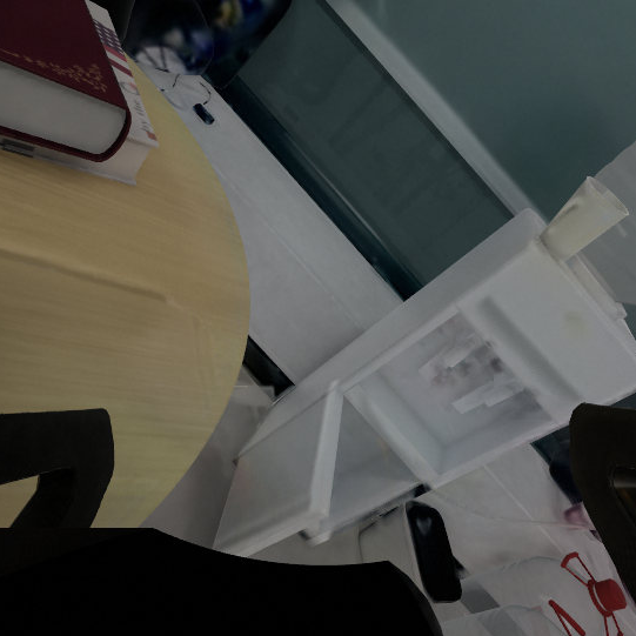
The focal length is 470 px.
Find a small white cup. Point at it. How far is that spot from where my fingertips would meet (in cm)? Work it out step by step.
Where the fingertips would meet: at (341, 434), depth ≈ 9.7 cm
Small white cup: at (577, 227), depth ≈ 69.1 cm
Ahead = object depth - fingertip depth = 69.1 - 9.7 = 59.4 cm
Right of the fingertips ≈ 36.8 cm
Down from the fingertips ≈ -18.2 cm
Total distance = √(ahead² + right² + down²) = √(59.4² + 36.8² + (-18.2)²) = 72.2 cm
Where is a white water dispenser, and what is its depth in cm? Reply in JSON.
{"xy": [463, 406], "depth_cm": 94.6}
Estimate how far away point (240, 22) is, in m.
1.281
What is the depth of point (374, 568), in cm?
1.6
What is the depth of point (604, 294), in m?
0.769
